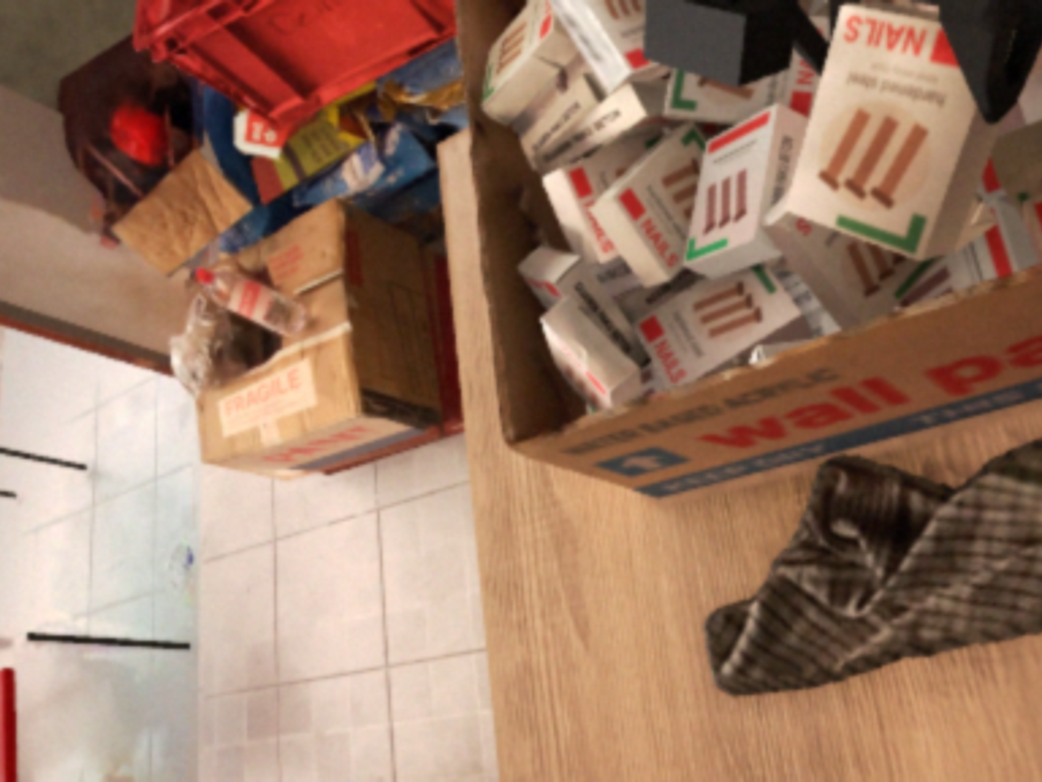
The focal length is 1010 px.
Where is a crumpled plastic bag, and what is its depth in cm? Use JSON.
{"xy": [183, 354], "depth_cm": 193.8}
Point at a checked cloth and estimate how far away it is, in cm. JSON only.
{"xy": [945, 563], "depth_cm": 63.1}
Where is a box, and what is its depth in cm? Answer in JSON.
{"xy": [929, 158], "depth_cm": 39.5}
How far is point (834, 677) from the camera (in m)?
0.664
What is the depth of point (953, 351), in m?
0.531
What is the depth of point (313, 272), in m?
1.854
